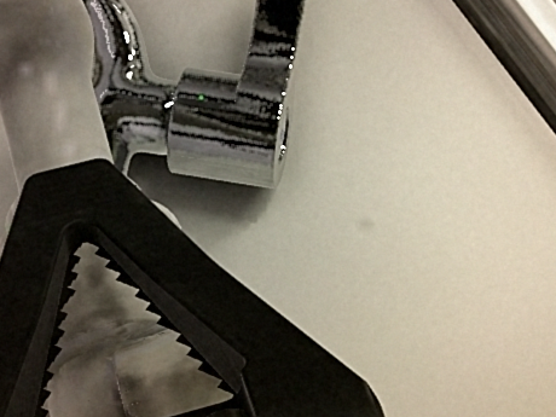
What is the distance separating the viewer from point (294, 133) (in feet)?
1.655

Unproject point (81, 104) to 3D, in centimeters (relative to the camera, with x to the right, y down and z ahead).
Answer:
(-3.9, -2.1, 36.5)

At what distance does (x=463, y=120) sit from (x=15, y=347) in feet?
0.842

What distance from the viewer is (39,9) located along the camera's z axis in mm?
372

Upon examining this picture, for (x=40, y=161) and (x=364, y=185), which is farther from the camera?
(x=364, y=185)

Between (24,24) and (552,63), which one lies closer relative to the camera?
(24,24)

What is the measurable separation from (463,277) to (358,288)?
0.095ft

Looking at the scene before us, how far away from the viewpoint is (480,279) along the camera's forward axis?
49.7cm

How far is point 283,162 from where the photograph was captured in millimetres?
491

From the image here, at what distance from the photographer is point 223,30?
1.679 ft

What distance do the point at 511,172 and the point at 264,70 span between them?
0.258 ft

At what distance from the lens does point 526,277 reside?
1.635 ft

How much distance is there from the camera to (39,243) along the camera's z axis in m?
0.293

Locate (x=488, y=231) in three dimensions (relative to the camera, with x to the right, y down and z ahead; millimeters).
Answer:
(57, 6, 501)

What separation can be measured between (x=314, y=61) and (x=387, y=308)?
73mm

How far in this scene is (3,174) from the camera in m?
0.492

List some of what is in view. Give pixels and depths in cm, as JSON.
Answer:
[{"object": "silver chrome water faucet", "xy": [138, 114], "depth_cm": 47.8}]

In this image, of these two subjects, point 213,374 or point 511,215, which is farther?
point 511,215
